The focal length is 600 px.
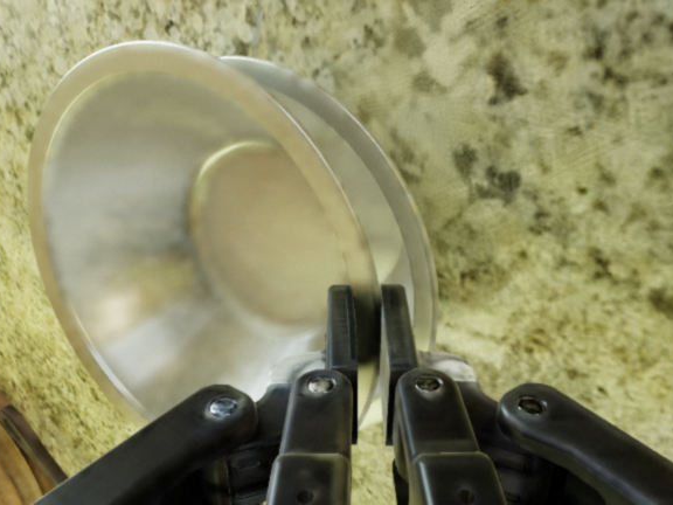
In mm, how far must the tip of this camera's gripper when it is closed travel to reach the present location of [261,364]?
80

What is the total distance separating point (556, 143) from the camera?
18.4cm

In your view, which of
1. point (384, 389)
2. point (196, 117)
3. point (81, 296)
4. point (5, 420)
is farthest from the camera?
point (5, 420)

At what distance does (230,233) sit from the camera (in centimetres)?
23.0

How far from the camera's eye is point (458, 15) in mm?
187

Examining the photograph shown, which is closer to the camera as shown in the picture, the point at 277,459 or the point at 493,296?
the point at 277,459

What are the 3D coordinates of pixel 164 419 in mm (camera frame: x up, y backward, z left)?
(-30, -106, 31)

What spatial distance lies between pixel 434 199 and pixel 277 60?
0.273 feet

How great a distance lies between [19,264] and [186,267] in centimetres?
25.9

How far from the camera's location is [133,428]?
427mm

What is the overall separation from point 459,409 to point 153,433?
0.178 ft

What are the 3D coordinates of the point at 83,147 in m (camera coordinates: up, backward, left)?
(0.035, -0.201, 0.085)

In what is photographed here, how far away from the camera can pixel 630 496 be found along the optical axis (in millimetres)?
92

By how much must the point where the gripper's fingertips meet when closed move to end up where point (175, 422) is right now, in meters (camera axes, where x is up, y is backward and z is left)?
(-0.013, 0.054, 0.036)

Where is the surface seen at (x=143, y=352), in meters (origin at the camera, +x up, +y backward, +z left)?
(-0.038, -0.229, 0.074)

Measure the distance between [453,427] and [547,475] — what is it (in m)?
0.023

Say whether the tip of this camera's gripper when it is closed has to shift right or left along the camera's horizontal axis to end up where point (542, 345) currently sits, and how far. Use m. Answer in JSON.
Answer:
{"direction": "right", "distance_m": 0.066}

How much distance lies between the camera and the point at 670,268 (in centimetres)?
17.9

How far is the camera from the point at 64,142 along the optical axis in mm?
195

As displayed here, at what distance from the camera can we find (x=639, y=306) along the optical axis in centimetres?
18.8

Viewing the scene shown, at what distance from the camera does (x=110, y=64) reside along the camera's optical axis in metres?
0.167

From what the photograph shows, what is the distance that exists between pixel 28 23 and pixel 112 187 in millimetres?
164

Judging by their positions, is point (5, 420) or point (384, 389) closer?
point (384, 389)

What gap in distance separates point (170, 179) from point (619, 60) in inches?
6.17

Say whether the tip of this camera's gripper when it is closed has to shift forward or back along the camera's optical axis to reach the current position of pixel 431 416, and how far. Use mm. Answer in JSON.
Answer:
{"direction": "back", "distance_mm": 54}

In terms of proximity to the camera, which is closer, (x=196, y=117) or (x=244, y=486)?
(x=244, y=486)

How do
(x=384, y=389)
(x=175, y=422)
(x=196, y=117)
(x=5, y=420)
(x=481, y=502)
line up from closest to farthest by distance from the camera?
1. (x=481, y=502)
2. (x=175, y=422)
3. (x=384, y=389)
4. (x=196, y=117)
5. (x=5, y=420)
